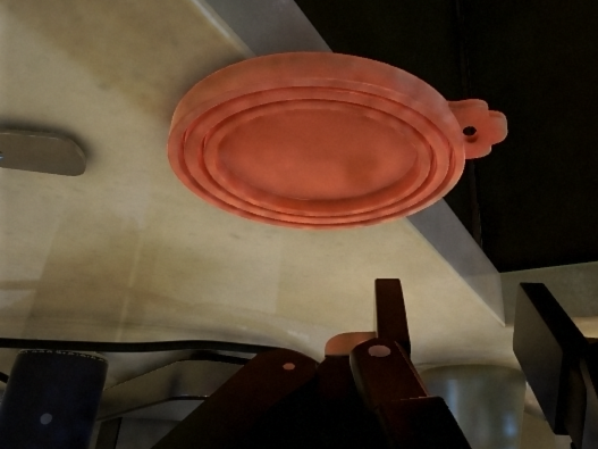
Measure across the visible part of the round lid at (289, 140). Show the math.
Physical span: about 10.2 cm
Opposite edges: (167, 140), (500, 140)
Span in the image = 500 - 167 = 333 px
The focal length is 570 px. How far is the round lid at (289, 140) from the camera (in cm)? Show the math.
Depth = focal length * physical span / span in the image = 570 * 10.2 / 333 = 17.5 cm
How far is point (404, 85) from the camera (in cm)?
15.4
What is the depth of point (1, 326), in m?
0.417
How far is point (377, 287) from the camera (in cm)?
15.4
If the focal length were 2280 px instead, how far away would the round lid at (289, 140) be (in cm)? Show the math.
Depth = focal length * physical span / span in the image = 2280 * 10.2 / 333 = 69.8 cm
